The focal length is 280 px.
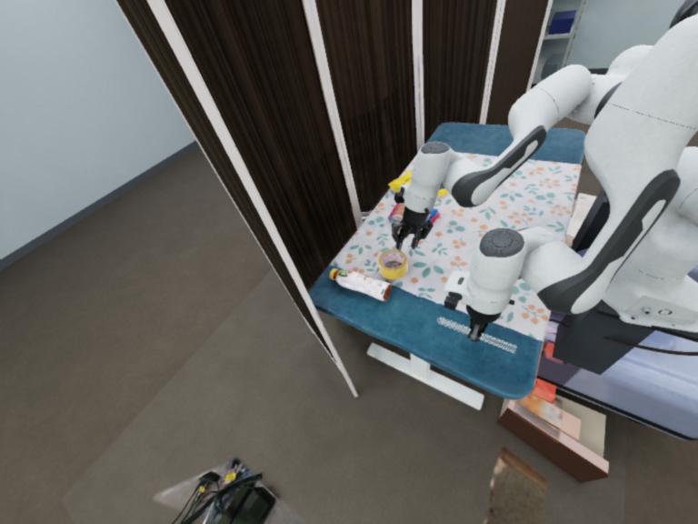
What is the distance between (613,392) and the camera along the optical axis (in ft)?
3.394

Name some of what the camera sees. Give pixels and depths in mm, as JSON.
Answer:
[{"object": "box", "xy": [558, 418], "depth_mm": 1064}, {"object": "white drink bottle", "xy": [361, 281], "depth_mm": 932}, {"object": "carton", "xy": [525, 423], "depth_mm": 1091}, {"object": "yellow tape roll", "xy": [394, 275], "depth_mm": 964}]

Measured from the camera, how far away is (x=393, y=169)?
73.96 inches

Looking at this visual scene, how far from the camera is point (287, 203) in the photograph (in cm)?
119.1

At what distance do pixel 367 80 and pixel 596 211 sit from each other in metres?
1.213

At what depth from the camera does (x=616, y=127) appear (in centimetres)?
39.2

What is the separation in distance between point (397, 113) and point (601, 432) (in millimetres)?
1726

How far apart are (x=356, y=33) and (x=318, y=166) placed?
727 millimetres

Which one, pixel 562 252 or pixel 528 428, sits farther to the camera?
pixel 528 428

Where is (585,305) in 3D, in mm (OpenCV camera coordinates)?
(391, 71, 471)

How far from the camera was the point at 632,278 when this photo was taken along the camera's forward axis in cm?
70.7

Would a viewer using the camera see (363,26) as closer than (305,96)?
No

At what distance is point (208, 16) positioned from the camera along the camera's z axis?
75.5 cm

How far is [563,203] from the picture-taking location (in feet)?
3.533

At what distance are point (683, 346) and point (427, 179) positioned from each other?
1127mm

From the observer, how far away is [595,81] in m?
0.714

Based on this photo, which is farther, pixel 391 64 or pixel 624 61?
pixel 391 64

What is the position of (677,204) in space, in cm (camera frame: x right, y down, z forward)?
(66.4, -11.7, 57.5)
